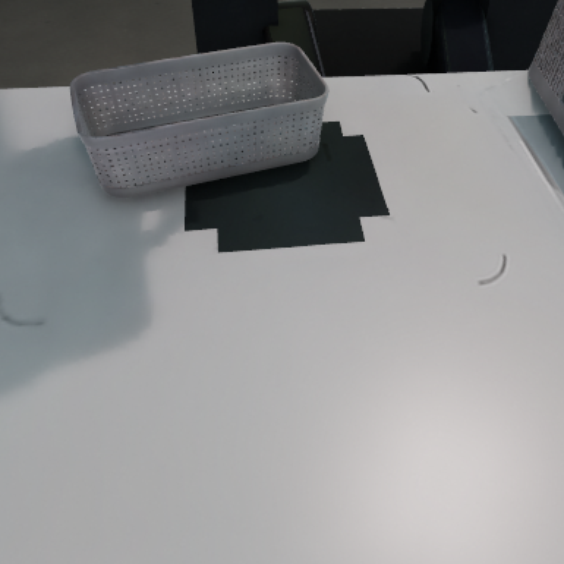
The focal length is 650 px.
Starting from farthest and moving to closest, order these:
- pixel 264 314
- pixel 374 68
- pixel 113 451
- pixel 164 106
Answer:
pixel 374 68, pixel 164 106, pixel 264 314, pixel 113 451

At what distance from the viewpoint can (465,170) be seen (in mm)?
500

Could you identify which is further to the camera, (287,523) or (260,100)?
(260,100)

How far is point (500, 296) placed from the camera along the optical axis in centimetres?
41.0

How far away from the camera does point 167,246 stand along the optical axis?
44.7cm

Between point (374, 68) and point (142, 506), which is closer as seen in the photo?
point (142, 506)

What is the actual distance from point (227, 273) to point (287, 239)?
0.164 ft

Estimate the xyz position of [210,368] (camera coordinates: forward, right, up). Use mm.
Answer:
(379, -40, -48)

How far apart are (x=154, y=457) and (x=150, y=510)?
27 millimetres

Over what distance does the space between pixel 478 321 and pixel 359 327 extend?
73 millimetres

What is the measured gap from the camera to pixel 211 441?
13.69 inches

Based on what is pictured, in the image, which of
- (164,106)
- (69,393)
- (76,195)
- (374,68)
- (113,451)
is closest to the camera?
(113,451)

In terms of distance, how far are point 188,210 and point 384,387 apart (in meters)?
0.197

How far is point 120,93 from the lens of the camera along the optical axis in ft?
1.679

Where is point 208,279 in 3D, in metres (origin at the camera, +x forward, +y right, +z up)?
(0.426, -0.047, 0.003)

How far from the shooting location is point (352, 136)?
0.533 metres

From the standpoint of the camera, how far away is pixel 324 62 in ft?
4.052

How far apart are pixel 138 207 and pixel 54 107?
0.163 meters

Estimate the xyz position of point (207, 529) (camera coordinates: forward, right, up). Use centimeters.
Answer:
(31.7, -3.4, -11.4)

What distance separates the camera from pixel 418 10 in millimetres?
1392

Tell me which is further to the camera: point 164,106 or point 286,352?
point 164,106

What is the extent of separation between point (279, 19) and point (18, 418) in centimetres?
90.1

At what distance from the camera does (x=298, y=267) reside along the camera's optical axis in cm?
43.2
